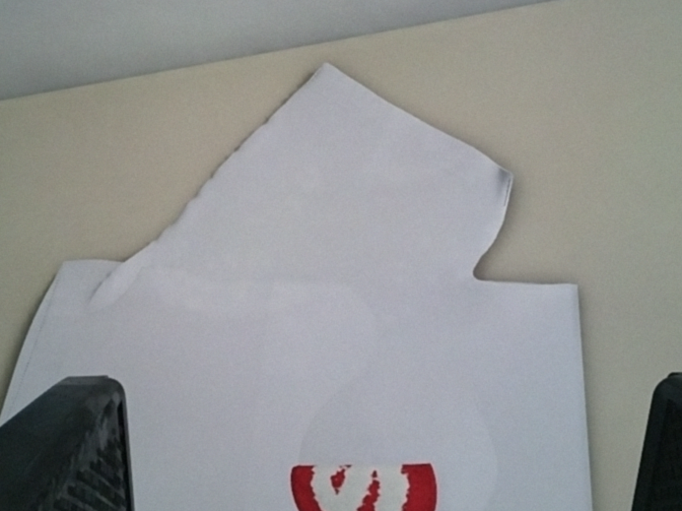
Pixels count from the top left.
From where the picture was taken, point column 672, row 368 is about 40 cm away.
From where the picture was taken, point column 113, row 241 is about 50 cm away.
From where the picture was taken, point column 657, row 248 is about 43 cm away.
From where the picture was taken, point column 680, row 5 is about 49 cm away.
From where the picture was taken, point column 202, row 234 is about 48 cm away.
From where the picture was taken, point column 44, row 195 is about 53 cm away.
